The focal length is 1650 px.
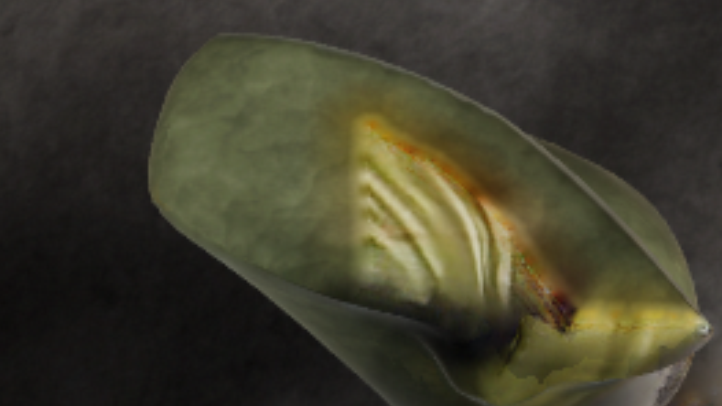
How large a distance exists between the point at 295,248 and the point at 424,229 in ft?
0.422

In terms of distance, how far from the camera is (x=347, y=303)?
1.618 meters

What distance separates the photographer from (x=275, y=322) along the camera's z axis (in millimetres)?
2257

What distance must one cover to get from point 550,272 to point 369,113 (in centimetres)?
28.1

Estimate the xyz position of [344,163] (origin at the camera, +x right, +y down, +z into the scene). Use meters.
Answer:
(-0.017, -0.041, 1.742)

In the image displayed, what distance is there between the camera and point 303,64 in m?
1.836

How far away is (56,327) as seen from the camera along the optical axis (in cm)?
243.0

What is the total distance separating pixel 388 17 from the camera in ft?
7.797

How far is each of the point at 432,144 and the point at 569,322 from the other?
0.259 metres

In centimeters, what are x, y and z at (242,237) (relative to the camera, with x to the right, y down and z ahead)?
(-11.7, 3.5, 167.4)

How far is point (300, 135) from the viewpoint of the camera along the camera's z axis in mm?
1775

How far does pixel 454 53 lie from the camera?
2298 millimetres

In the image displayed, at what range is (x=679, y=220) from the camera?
2036mm

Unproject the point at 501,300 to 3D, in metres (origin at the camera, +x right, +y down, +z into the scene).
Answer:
(0.139, 0.097, 1.641)

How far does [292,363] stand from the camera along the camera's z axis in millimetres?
2218
